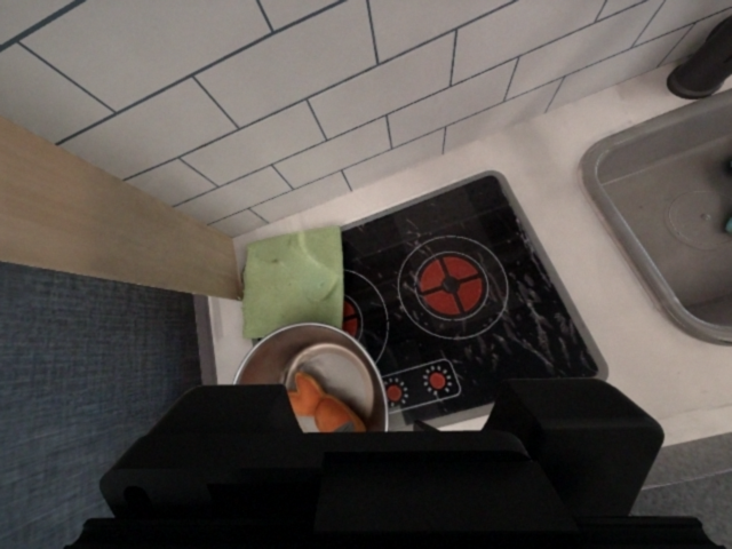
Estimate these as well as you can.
**Question:** Please verify whether the lens is less than 9.3 cm from the spot at pixel x=633, y=76.
**Answer:** no

**Question:** What's the front-to-back distance from the spot at pixel x=580, y=214 to the spot at pixel x=647, y=170, relative to the camera (cm)?
**Answer:** 5.4

**Question:** Estimate the camera's range to the green cloth near x=307, y=273. [cm]
**Answer:** 24.7

**Question:** Calculate the distance from the spot at pixel x=633, y=76 to the green cloth near x=307, y=273. [cm]
**Answer:** 35.1

**Question:** does the spot at pixel x=726, y=419 sit closer to the lens than the spot at pixel x=54, y=103 does
**Answer:** no

**Question:** distance from camera to the spot at pixel x=504, y=82 (cm)?
**Answer:** 19.8

